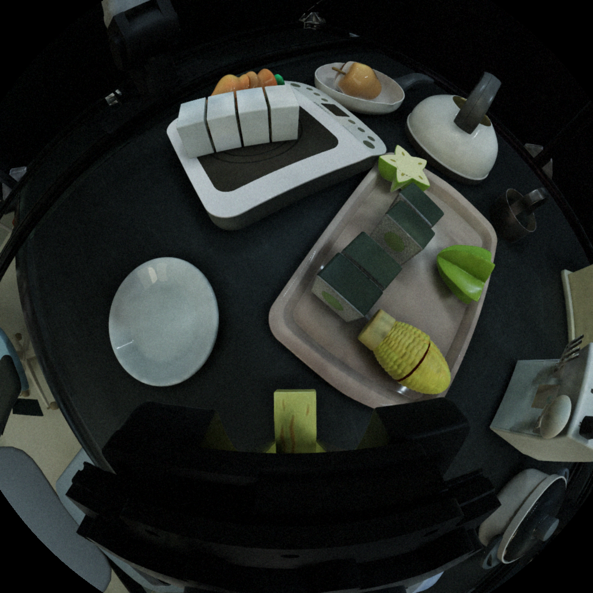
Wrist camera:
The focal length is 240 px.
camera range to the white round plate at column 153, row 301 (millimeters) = 172
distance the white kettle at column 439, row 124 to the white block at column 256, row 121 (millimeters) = 189
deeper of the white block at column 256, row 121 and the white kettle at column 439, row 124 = white kettle
